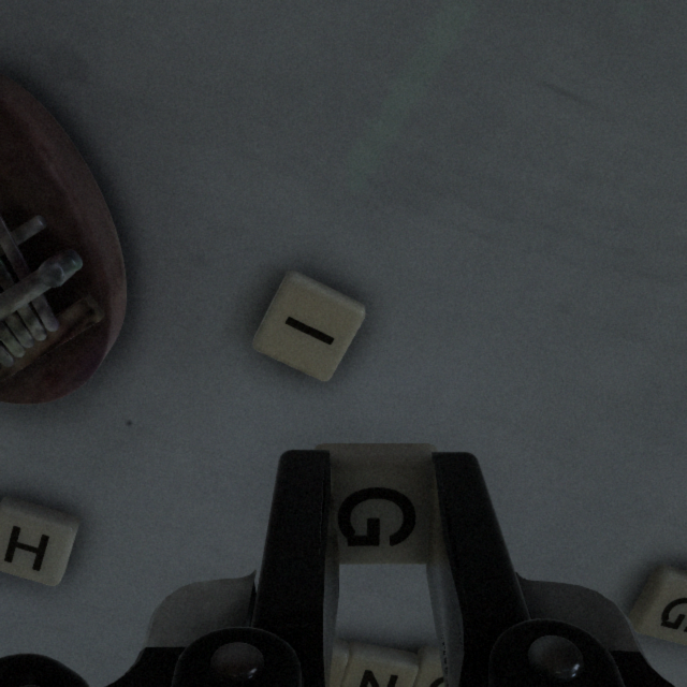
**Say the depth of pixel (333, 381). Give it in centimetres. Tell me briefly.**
17.7 cm.

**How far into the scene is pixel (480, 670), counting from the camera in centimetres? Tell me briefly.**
Approximately 8.0 cm.

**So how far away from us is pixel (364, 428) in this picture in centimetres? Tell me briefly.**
About 18.2 cm from the camera.

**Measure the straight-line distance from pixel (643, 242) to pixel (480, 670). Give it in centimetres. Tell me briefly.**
Straight line: 11.4 cm.

